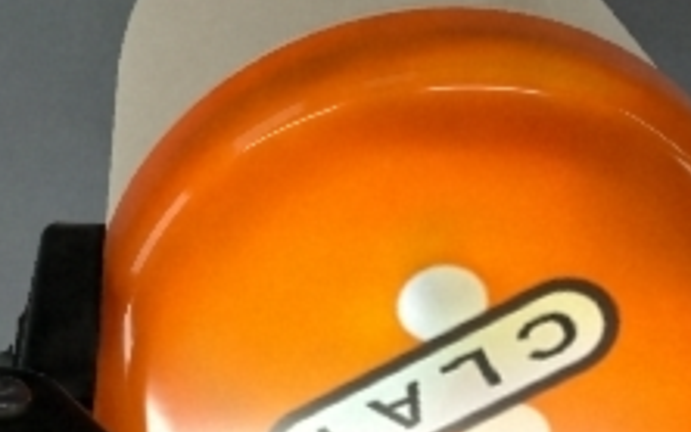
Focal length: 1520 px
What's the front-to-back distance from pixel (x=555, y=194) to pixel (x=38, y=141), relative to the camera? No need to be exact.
Approximately 14 centimeters.
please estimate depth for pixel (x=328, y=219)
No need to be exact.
Roughly 14 centimeters.
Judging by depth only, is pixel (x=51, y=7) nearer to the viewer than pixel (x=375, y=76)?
No
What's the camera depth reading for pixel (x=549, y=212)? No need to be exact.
It's roughly 14 centimeters from the lens.
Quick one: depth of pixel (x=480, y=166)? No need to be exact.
That's 14 centimeters.
